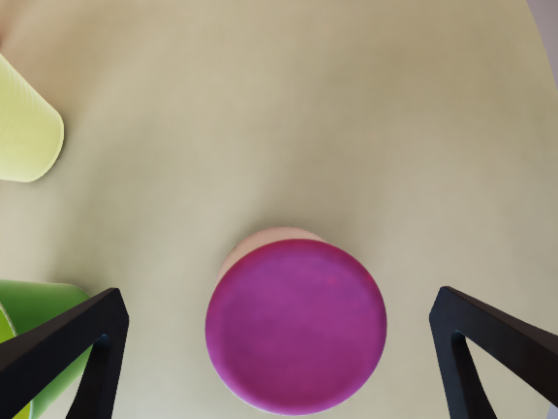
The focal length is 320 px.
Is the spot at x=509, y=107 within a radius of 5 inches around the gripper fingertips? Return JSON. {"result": false}
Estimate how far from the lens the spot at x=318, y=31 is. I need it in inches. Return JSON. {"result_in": 7}
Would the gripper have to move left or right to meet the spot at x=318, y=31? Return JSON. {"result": "right"}
